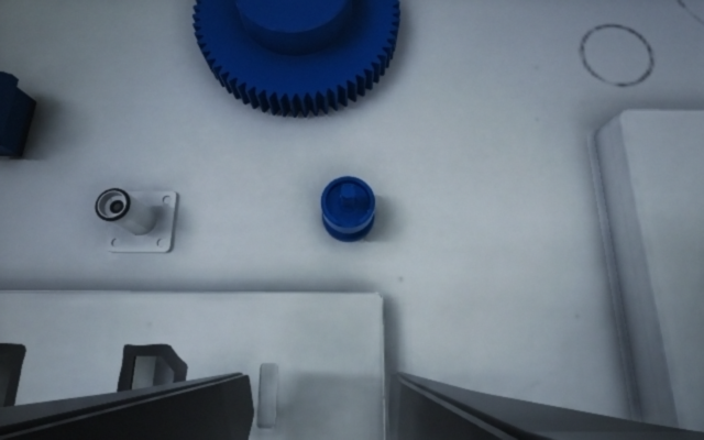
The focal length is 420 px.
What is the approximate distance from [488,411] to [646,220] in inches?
3.71

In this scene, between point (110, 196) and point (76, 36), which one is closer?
point (110, 196)

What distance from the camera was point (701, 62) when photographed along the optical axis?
132 mm

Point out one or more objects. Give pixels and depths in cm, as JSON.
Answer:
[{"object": "blue stepped cylinder", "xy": [339, 217], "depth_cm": 10.4}]

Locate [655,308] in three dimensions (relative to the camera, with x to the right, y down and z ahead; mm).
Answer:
(71, 21, 98)

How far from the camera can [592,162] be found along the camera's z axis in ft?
0.40

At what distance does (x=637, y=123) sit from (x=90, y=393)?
15.2cm

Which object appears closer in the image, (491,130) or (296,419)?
(296,419)

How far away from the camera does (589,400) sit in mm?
105

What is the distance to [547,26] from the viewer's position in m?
0.14

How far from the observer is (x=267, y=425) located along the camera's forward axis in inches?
3.78

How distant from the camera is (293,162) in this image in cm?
12.2

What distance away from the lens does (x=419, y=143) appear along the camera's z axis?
124mm

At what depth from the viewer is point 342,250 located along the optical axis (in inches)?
4.53

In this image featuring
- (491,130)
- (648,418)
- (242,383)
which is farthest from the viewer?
(491,130)

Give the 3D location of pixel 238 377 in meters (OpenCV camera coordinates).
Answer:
(-0.021, 0.029, 0.075)

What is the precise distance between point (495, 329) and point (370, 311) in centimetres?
3.5

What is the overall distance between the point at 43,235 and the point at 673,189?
0.551 ft
